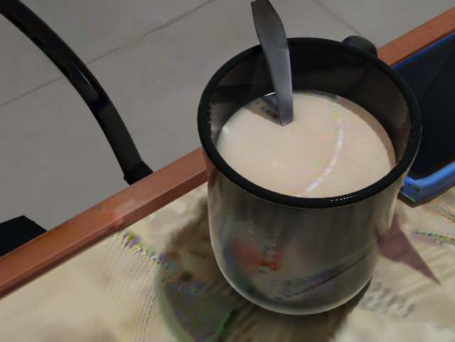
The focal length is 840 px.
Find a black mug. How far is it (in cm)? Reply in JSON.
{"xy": [341, 182], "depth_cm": 32.9}
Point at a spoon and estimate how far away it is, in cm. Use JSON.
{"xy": [268, 30], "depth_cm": 33.2}
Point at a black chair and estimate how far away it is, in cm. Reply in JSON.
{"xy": [134, 169], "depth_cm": 49.9}
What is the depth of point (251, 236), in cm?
32.4
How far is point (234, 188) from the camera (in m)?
0.301
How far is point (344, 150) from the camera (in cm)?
33.9
